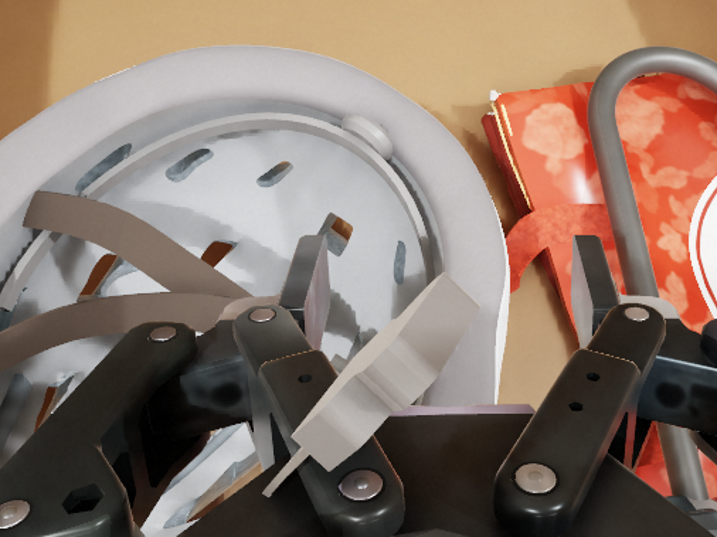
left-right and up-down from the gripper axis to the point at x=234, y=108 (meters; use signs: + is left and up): 0.090, 0.002
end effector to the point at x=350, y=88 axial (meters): 0.127
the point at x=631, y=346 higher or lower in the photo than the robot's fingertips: lower
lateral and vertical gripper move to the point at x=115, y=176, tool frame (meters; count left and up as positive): 0.135, -0.021
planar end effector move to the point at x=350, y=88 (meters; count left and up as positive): 0.042, 0.010
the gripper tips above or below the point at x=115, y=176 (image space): below
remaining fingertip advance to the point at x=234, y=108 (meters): 0.126
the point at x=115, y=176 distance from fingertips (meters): 0.176
